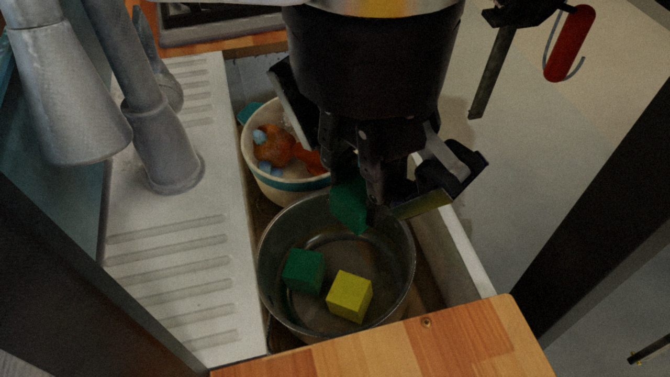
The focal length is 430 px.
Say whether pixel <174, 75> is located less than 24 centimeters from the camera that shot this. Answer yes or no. no
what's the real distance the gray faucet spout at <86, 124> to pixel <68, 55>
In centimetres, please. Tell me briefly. Around 2.7 centimeters.
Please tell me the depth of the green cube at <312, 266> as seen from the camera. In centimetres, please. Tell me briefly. Close to 37.4 centimeters.
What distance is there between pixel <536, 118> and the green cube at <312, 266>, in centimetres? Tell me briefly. Around 107.0 centimeters, point to point.
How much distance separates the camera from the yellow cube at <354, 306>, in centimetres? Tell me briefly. Roughly 34.8 centimeters.
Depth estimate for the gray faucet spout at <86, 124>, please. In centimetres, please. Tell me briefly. Close to 17.5 centimeters.
